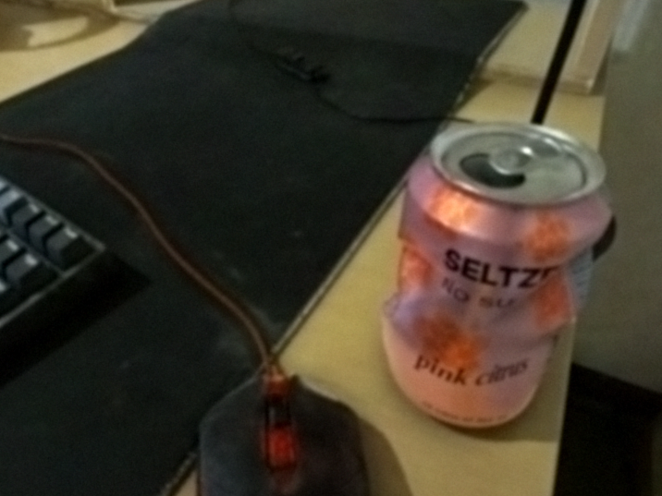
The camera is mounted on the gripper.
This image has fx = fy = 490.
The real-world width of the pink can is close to 69 millimetres.
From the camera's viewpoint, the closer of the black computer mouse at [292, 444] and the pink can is the pink can.
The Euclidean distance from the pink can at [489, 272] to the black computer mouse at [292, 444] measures 97 millimetres.
